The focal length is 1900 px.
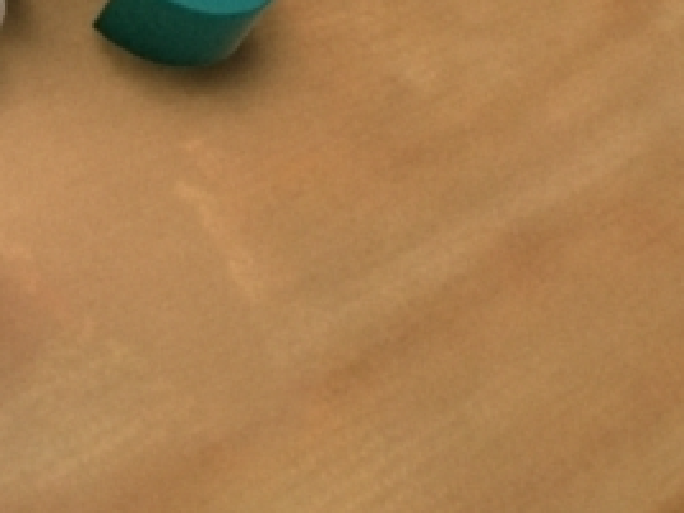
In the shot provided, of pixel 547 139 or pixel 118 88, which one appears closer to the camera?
pixel 118 88

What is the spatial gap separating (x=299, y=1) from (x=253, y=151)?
52mm

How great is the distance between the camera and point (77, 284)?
37.2cm

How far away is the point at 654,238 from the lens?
0.474 m

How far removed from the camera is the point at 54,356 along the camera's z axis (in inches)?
14.21

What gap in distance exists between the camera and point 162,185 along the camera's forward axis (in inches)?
15.65

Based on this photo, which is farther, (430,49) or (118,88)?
(430,49)

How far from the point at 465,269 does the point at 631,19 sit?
12.1 centimetres

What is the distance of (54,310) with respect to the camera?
1.202 feet

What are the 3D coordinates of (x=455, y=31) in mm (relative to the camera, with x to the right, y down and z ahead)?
(29, -56, 476)

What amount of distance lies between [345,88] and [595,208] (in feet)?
0.235

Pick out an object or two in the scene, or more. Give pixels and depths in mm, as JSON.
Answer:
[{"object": "teal block", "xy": [187, 29], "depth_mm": 406}]

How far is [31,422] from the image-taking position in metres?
0.351

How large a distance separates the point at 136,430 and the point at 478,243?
11.1 cm

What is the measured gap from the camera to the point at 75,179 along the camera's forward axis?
38.6cm

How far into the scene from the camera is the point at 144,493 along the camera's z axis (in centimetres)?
35.6

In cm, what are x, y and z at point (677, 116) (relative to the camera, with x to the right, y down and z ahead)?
(8.9, -3.7, 50.6)
